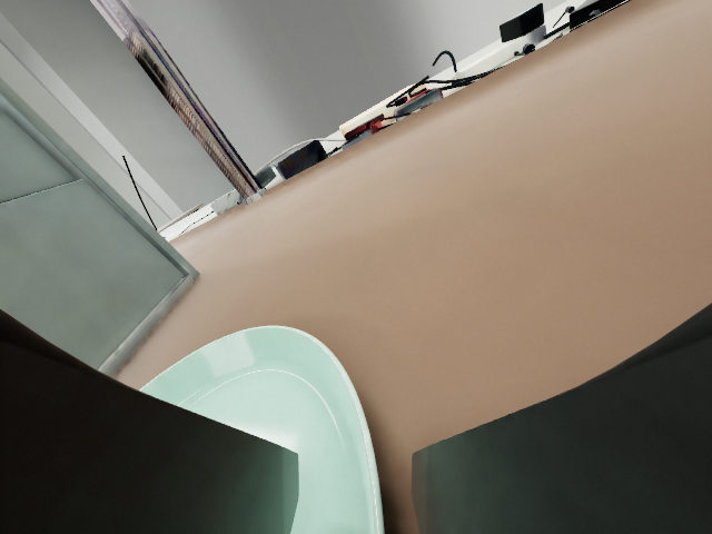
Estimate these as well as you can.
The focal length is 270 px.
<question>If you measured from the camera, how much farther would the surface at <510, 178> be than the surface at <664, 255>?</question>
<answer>Depth-wise, the surface at <510, 178> exceeds the surface at <664, 255> by 8.9 centimetres.</answer>
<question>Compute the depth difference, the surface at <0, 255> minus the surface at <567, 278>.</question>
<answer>Compared with the surface at <567, 278>, the surface at <0, 255> is farther from the lens by 11.3 centimetres.</answer>
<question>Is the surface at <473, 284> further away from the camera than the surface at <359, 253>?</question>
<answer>no</answer>
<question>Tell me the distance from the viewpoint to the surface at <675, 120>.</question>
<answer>In camera coordinates, the surface at <675, 120> has a depth of 14.6 centimetres.</answer>
